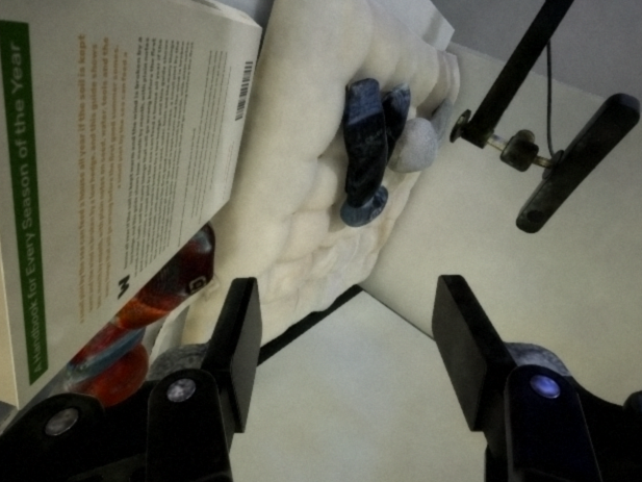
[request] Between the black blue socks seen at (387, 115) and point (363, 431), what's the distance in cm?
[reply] 36.3 cm
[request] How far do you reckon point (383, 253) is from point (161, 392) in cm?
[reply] 67.6 cm
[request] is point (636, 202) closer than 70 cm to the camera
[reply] yes
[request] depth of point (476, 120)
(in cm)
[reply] 43.4 cm
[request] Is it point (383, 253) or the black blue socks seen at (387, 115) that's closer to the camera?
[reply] the black blue socks seen at (387, 115)
